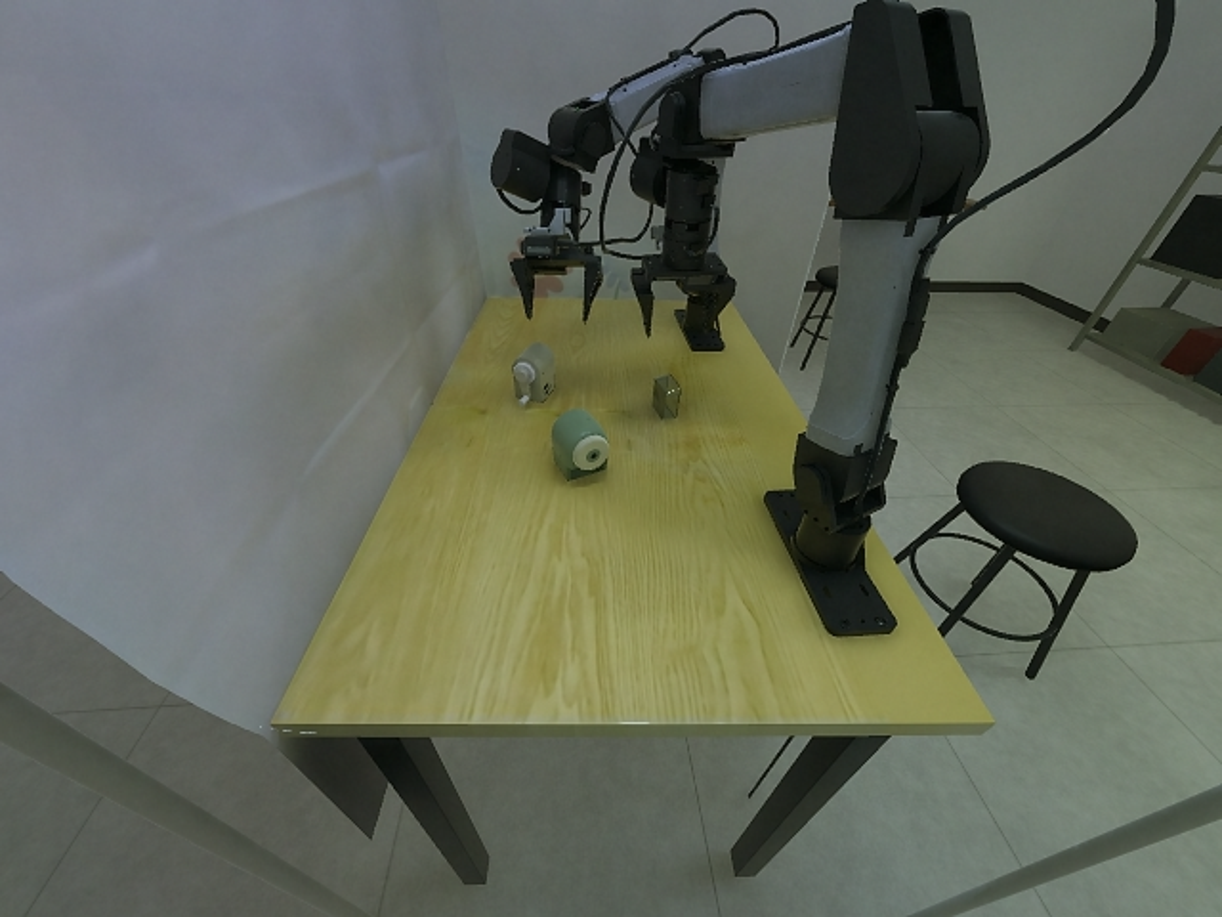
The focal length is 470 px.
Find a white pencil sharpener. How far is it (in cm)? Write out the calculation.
Location: (535, 373)
Edges: (531, 343), (537, 402)
Size in pixels = √((537 - 531)² + (402 - 343)²) = 59 px
Physical size ≈ 9.4 cm
Depth = focal length · physical size / size in pixels = 470 · 9.4 / 59 = 74.9 cm
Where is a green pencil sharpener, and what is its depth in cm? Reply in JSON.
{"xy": [577, 434], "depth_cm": 58.0}
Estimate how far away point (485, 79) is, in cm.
89.1
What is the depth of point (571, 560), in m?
0.518
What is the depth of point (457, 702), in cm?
39.7
